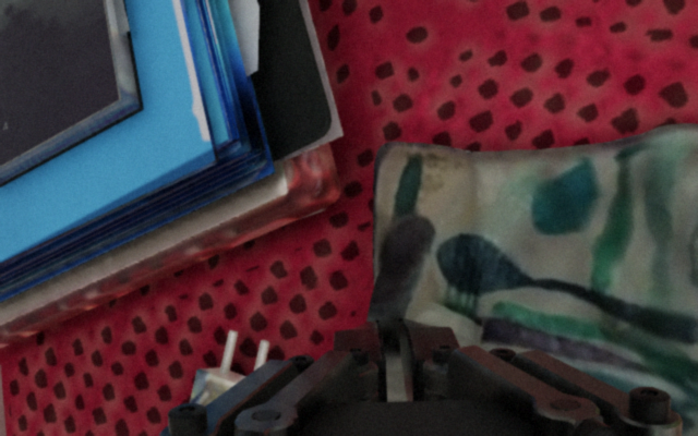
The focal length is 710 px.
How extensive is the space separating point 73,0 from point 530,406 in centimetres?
22.2

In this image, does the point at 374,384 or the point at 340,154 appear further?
the point at 340,154

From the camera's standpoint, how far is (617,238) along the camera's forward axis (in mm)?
242

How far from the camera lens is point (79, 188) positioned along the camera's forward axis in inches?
10.41

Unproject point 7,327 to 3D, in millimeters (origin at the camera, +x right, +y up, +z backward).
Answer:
(-163, -52, -337)

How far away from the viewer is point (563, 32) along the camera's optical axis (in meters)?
0.269

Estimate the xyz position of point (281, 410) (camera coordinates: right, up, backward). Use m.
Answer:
(-0.012, -0.034, -0.125)

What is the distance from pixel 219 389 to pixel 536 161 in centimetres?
15.6

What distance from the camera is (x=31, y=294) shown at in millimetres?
331

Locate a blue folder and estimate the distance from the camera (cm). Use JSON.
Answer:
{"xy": [81, 195], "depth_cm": 26.3}

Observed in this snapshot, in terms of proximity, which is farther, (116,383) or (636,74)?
(116,383)

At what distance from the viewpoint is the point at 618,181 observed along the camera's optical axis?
246mm

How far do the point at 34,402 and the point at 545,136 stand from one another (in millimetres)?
291

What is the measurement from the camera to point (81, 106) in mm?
251

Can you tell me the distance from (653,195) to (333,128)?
115mm

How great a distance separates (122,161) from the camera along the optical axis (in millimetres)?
256

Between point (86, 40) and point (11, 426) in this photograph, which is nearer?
point (86, 40)

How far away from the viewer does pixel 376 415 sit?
13.6cm
